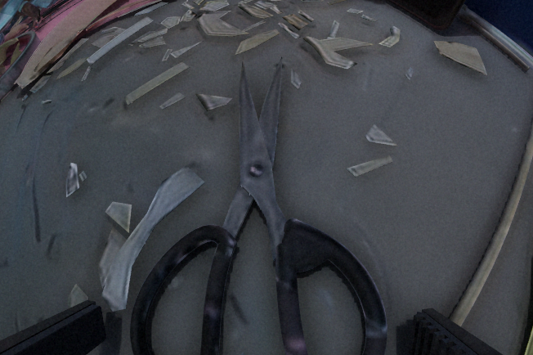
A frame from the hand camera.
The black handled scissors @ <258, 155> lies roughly 0.06 meters from the fingertips.
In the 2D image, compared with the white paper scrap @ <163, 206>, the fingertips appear lower.
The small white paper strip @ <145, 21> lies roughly 0.19 meters from the fingertips.
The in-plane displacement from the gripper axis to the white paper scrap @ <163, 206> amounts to 0.03 meters to the left and 0.04 meters up.
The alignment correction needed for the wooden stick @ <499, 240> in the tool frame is 0.09 meters to the right and 0.02 meters up.
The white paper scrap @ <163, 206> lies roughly 0.05 meters from the fingertips.
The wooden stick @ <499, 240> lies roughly 0.09 meters from the fingertips.
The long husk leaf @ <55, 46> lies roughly 0.23 meters from the fingertips.
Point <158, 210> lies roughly 0.05 meters from the fingertips.
